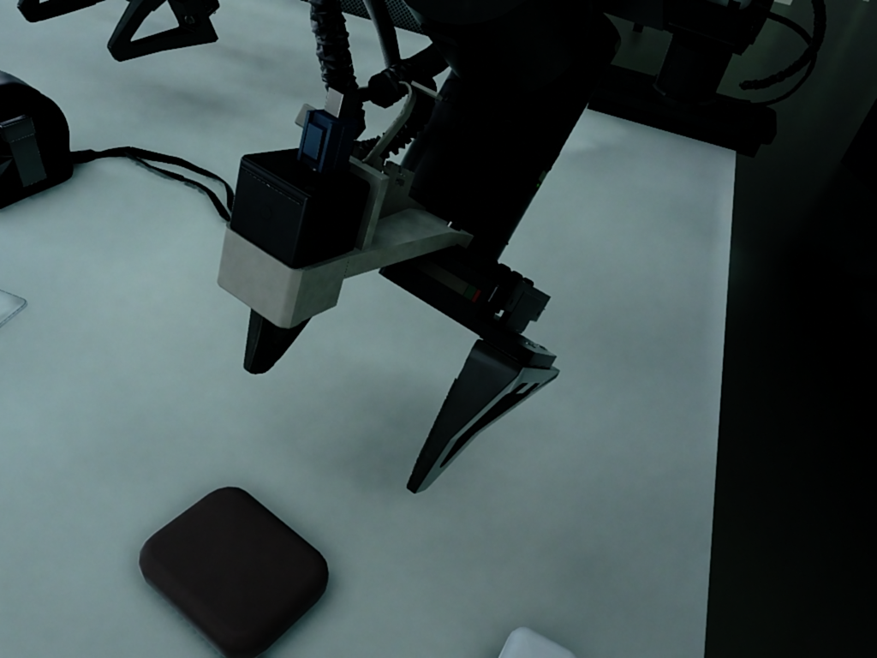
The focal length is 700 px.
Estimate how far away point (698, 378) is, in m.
0.48
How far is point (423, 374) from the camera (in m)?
0.45
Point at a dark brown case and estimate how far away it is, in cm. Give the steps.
Position in the image: (268, 587)
Edge pixels: (178, 514), (292, 625)
Span in pixels = sqrt((292 - 178)^2 + (625 - 514)^2) = 159 px
Physical span ≈ 7.6 cm
Distance = focal length * physical span / span in pixels = 700 * 7.6 / 159 = 33.5 cm
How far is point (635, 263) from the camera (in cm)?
56.3
